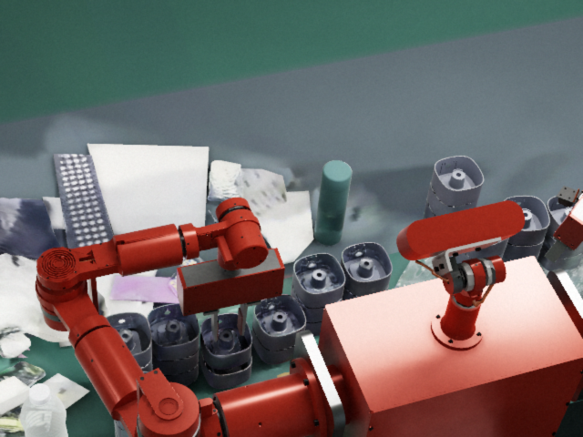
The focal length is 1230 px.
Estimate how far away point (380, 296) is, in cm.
159.4
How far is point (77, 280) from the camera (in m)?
1.708
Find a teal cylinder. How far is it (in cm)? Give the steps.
Position in the image: (326, 215)
Opposite edges: (318, 200), (347, 204)
Apparent size = sqrt((347 - 318)^2 + (204 - 200)^2) = 29 px
Real size ≈ 5.3 cm
Distance from the camera = focal length * real size / apparent size = 1230 * 5.3 / 29 = 224.8 cm
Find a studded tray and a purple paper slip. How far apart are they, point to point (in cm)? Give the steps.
Studded tray: at (96, 229), depth ≈ 226.9 cm
Purple paper slip: at (126, 285), depth ≈ 218.9 cm
Difference across the image ≈ 11.9 cm
Depth difference = 226.9 - 218.9 = 8.0 cm
Distance = sqrt(difference across the image^2 + depth difference^2) = sqrt(11.9^2 + 8.0^2) = 14.3 cm
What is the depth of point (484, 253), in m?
2.158
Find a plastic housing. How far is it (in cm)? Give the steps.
Position in the image: (321, 288)
Opposite edges: (318, 253), (318, 307)
Apparent size = 307 - 253 = 54 px
Real size ≈ 9.7 cm
Distance from the camera = focal length * real size / apparent size = 1230 * 9.7 / 54 = 220.9 cm
